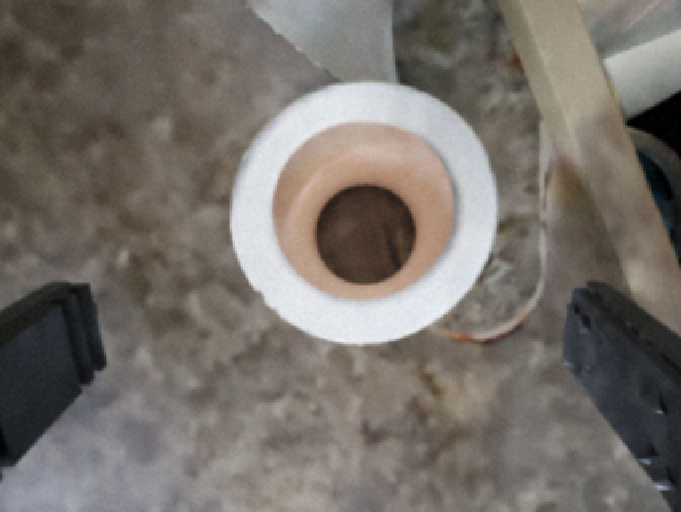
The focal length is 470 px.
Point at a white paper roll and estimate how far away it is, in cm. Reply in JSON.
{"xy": [323, 133], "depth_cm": 12.7}
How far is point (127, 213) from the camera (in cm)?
22.2
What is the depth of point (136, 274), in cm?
22.2
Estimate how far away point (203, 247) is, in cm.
22.2
